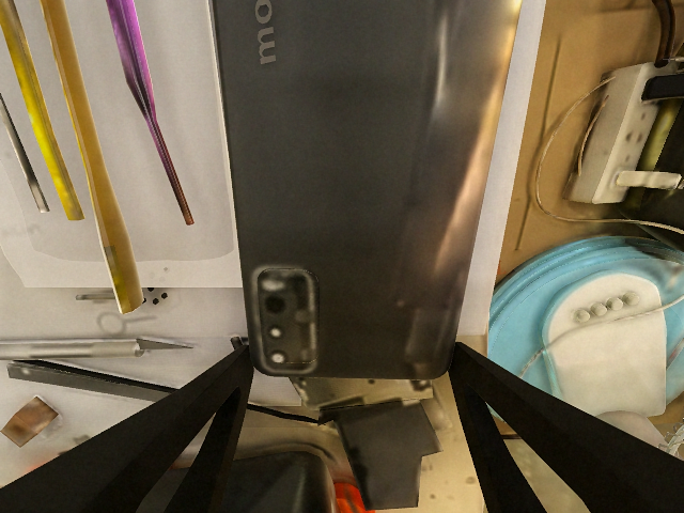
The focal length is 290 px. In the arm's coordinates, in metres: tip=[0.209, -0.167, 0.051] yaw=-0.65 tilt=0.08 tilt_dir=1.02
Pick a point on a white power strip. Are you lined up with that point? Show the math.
White power strip: pixel (621, 118)
Going straight down, the gripper lands at: (349, 332)
Gap right in the picture ≈ 0.243 m
Gap up in the picture ≈ 0.103 m
Picture right, in the arm's axes = (cos(yaw), sin(yaw)) = (cos(-0.65), sin(-0.65)) = (0.796, -0.605)
Picture up, in the arm's axes = (-sin(yaw), cos(yaw)) = (0.605, 0.796)
Move = gap right × picture right + gap up × picture up = 0.243 × (0.796, -0.605) + 0.103 × (0.605, 0.796) = (0.256, -0.065) m
Target = tip + move = (0.209, -0.167) + (0.256, -0.065) = (0.465, -0.232) m
Distance to move = √(0.256² + (-0.065)²) = 0.264 m
Lined up (within 0.02 m)? 0.264 ≥ 0.02, so no
